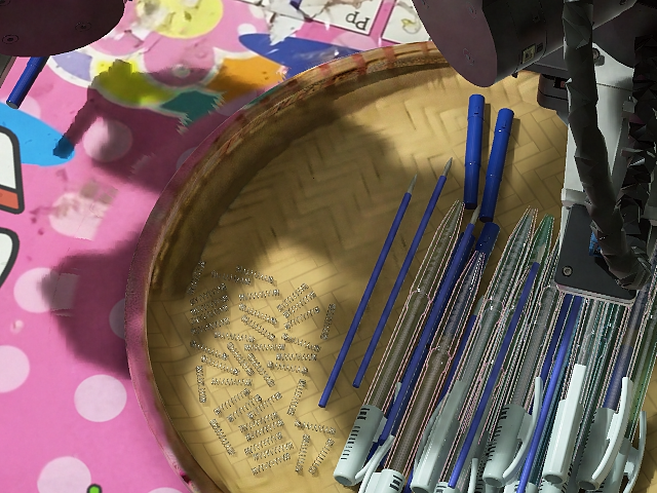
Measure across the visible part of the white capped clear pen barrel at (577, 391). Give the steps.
Real size ≈ 1.0 cm
Edges: (562, 388), (587, 394)
Size in pixels = √((587 - 562)² + (394 - 388)²) = 26 px
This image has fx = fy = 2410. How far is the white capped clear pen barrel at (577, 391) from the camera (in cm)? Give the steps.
Depth = focal length · real size / size in pixels = 2410 · 1.0 / 26 = 92.7 cm
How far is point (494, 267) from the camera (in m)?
1.04
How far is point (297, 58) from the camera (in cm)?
109.8
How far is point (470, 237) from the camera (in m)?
1.04
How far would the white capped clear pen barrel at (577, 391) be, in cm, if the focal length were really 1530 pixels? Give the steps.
Depth = focal length · real size / size in pixels = 1530 · 1.0 / 26 = 58.8 cm
